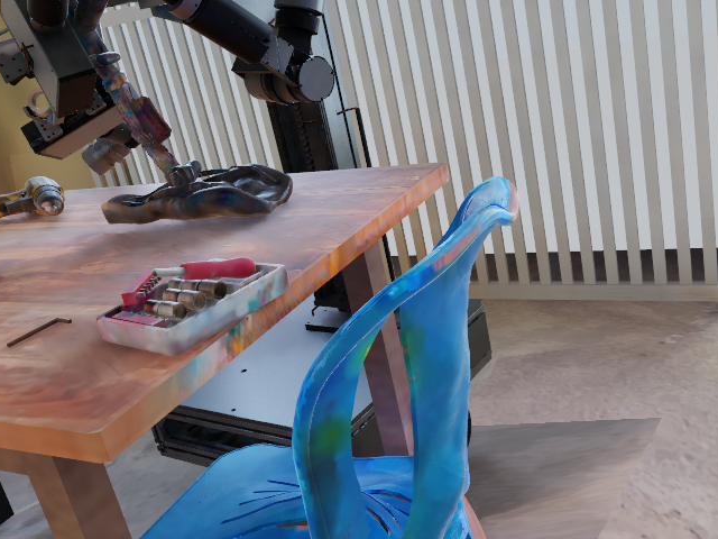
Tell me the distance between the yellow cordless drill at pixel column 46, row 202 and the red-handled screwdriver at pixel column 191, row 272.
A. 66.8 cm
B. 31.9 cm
A
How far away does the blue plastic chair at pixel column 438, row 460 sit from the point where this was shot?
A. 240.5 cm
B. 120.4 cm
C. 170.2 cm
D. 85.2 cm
D
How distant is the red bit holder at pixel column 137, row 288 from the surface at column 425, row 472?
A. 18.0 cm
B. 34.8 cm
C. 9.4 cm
B
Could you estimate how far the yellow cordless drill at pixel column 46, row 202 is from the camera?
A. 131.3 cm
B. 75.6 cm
A
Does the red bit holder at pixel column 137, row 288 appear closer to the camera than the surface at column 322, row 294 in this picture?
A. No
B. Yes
B
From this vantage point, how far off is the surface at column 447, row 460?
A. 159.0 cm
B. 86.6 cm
B
